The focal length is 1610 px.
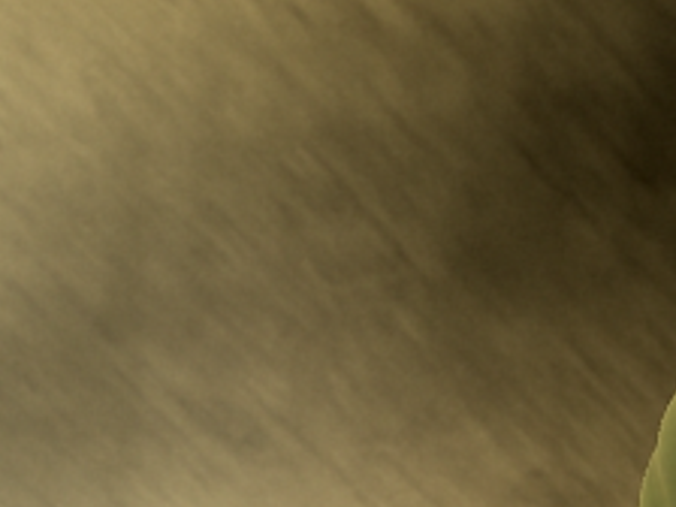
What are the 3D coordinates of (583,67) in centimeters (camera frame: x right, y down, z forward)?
(2.9, -2.2, 18.7)

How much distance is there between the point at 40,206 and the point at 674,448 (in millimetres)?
104

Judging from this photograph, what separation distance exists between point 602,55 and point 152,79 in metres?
0.052

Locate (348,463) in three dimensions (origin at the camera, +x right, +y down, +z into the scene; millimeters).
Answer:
(1, 25, 191)

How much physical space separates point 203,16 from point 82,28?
13 millimetres

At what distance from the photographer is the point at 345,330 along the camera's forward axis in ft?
0.620

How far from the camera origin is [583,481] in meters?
0.194

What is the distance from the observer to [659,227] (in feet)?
0.625

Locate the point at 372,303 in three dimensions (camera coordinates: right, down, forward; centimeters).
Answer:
(0.4, 0.6, 18.9)

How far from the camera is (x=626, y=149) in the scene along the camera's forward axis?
189 millimetres

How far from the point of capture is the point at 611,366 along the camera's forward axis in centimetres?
19.2

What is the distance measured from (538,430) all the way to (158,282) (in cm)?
4.9

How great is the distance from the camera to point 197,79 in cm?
18.4

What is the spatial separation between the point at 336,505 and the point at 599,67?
2.37 inches

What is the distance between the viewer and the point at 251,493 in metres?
0.191

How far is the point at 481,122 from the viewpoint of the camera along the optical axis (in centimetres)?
18.7

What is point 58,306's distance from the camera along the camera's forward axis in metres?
0.186
